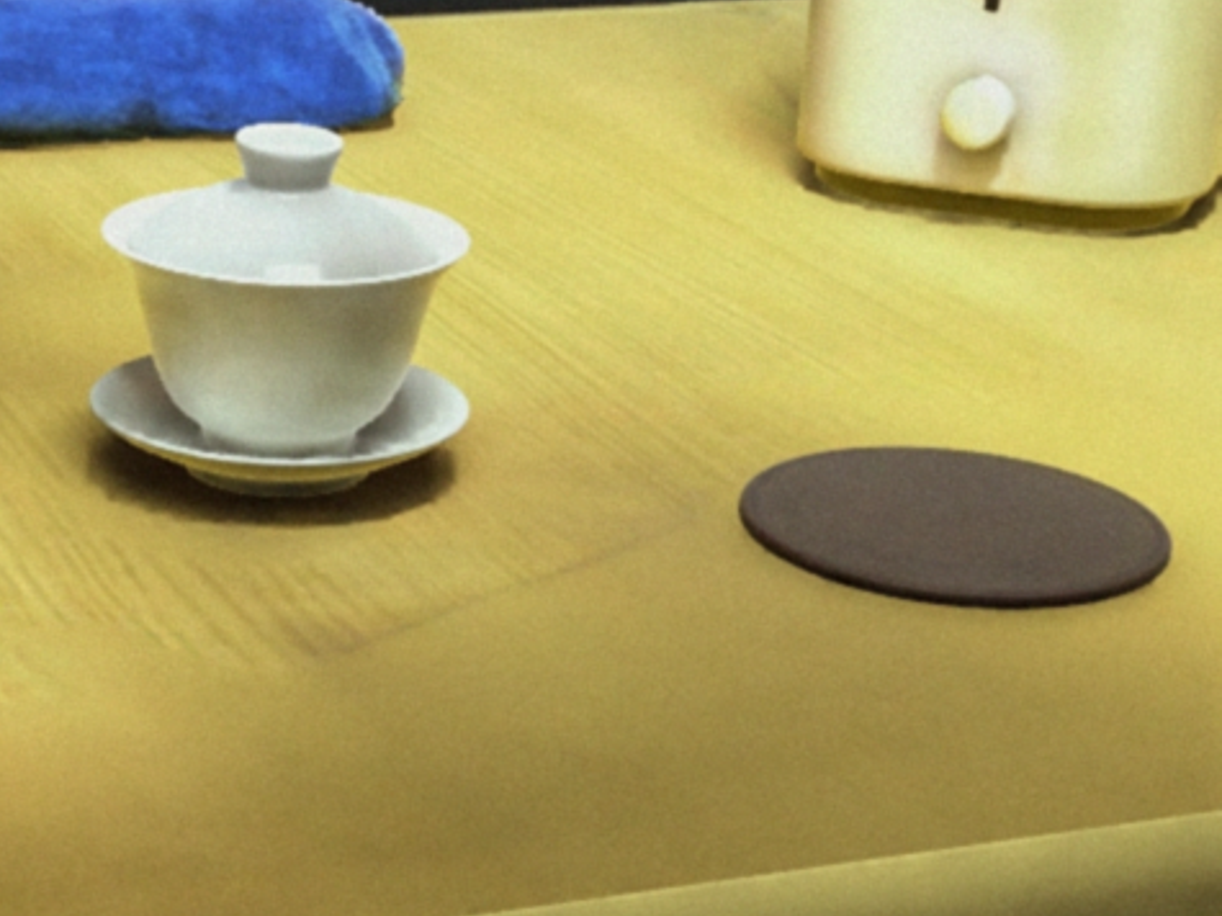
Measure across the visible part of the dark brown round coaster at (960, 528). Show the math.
True span ≈ 9.9 cm
Edge pixels: (738, 504), (1170, 552)
Span in the image = √((1170 − 738)² + (552 − 504)²) = 435 px
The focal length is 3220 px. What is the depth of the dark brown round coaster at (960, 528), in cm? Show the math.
Distance from the camera = focal length × true span ÷ span in the image = 3220 × 9.9 ÷ 435 = 73.3 cm
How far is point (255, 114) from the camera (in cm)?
109.3
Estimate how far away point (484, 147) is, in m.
1.096
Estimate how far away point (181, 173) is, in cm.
105.2
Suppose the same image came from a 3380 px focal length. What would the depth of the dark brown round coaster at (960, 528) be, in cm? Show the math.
Distance from the camera = focal length × true span ÷ span in the image = 3380 × 9.9 ÷ 435 = 76.9 cm
